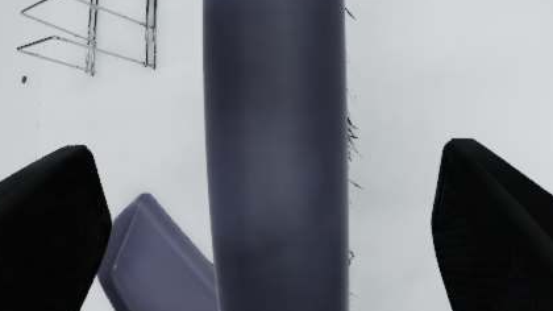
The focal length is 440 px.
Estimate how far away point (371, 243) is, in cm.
28.5
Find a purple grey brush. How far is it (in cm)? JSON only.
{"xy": [265, 27], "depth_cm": 7.4}
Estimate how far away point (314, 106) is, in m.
0.076
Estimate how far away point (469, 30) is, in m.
0.287
